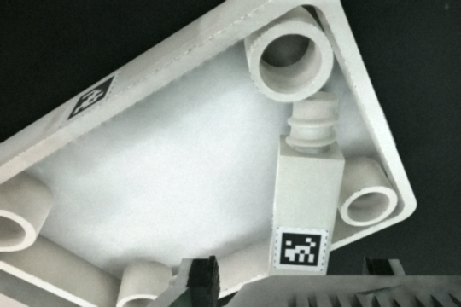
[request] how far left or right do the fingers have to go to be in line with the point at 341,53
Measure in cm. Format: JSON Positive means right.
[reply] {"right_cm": 2}
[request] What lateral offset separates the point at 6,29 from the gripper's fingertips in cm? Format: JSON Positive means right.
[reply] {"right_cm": -11}
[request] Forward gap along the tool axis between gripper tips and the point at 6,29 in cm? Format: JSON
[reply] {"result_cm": 3}
